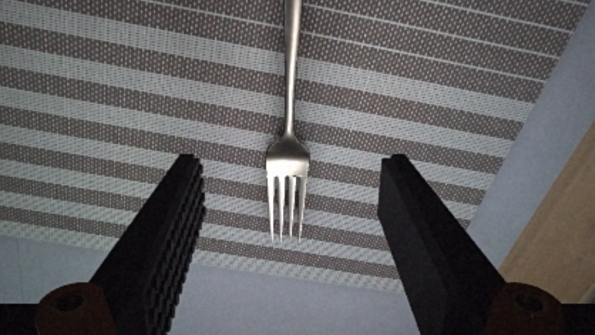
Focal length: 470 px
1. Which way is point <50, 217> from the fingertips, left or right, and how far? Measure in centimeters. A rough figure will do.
left: 14 cm
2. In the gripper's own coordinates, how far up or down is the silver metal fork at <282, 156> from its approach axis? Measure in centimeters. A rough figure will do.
down: 3 cm
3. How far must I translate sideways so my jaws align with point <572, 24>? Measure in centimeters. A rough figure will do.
right: 13 cm
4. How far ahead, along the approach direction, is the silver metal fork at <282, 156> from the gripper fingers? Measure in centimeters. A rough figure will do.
9 cm
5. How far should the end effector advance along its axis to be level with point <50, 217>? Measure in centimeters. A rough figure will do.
10 cm
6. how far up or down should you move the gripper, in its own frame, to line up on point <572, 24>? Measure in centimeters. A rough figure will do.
up: 4 cm
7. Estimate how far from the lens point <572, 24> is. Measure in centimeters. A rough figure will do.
22 cm
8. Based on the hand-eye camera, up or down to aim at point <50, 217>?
down
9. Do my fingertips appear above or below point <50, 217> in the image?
above
